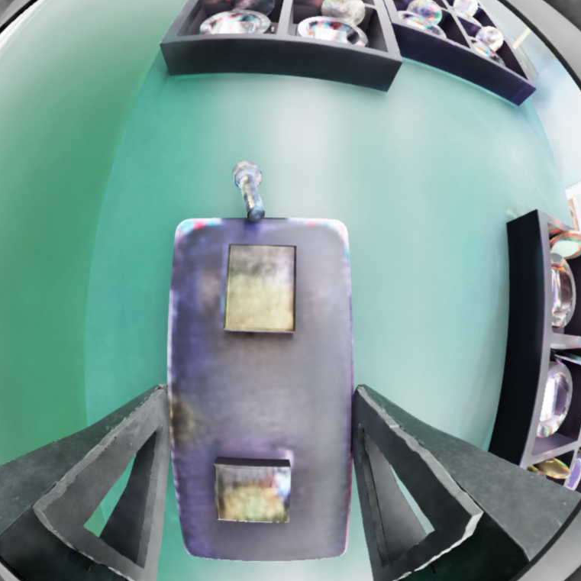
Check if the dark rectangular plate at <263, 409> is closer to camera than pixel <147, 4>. yep
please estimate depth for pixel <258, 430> 3.4 inches
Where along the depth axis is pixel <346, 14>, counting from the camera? 5.4 inches
